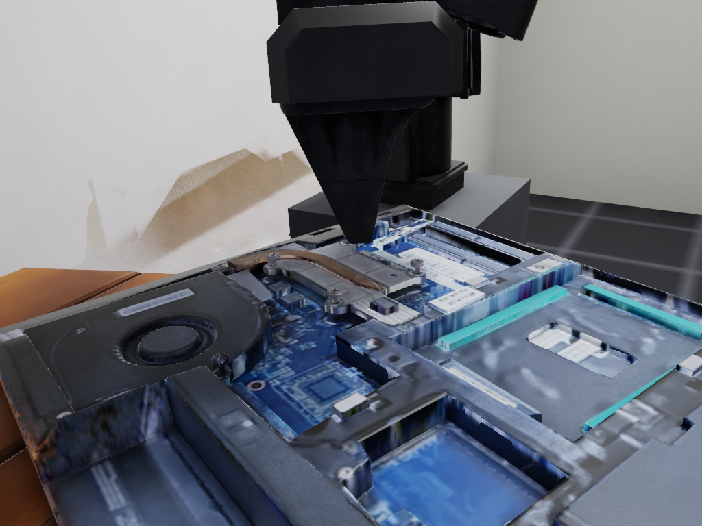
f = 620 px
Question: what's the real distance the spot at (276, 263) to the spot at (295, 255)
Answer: Just about 10 millimetres.

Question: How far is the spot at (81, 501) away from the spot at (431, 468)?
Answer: About 102 millimetres.

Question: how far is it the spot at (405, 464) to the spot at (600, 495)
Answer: Straight line: 53 millimetres.

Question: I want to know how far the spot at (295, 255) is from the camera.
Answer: Roughly 300 millimetres.

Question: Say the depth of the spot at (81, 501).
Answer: 178 millimetres, roughly.

